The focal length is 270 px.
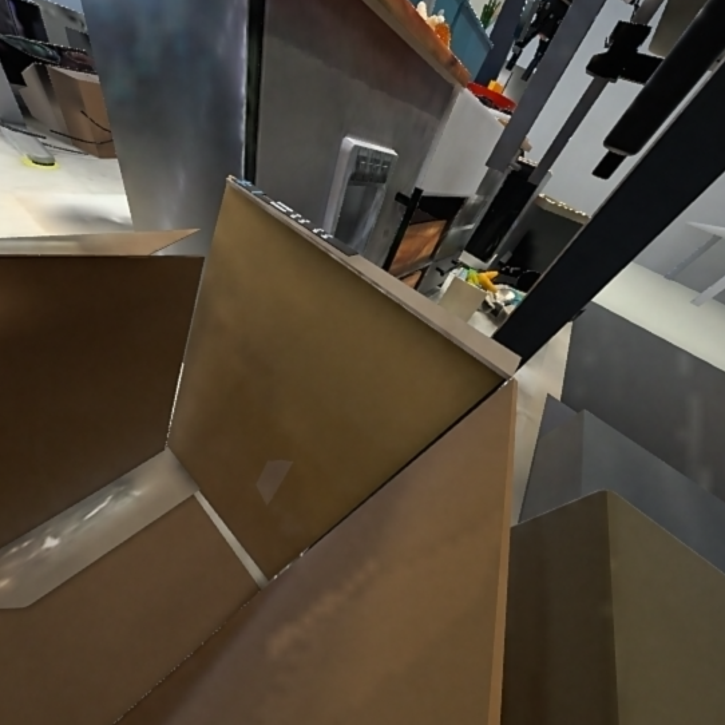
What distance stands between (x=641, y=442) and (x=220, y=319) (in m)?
1.211

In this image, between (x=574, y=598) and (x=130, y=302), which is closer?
(x=574, y=598)

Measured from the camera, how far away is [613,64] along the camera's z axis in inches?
11.81

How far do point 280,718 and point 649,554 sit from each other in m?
0.148

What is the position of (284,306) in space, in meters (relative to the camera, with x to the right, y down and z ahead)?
(-0.065, -0.049, 0.214)

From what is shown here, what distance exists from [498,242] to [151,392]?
140.2 cm

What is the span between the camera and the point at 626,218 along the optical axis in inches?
8.85

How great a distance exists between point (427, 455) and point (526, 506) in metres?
0.553

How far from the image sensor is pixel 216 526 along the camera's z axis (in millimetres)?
398

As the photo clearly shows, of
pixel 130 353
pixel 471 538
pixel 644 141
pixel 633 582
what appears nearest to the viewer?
pixel 471 538

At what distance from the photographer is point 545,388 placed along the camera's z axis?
910 mm

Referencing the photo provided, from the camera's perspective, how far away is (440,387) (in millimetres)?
164

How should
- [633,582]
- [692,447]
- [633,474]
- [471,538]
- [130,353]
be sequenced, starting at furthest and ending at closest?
[692,447]
[633,474]
[130,353]
[633,582]
[471,538]

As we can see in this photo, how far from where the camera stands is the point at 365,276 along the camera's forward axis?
0.158 meters

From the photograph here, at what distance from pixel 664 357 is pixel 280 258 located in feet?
6.958

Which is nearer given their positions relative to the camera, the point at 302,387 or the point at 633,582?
the point at 633,582

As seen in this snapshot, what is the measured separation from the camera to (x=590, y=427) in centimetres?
58.7

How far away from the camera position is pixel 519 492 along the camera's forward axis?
605mm

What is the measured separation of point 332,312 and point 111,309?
0.161 m

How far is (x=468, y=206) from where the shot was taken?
76.6 cm

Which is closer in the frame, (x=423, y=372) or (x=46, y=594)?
(x=423, y=372)

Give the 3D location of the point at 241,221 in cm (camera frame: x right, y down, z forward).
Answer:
(-10.3, -12.2, 21.1)

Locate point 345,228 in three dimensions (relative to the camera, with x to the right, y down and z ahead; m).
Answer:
(-0.028, -0.218, 0.399)
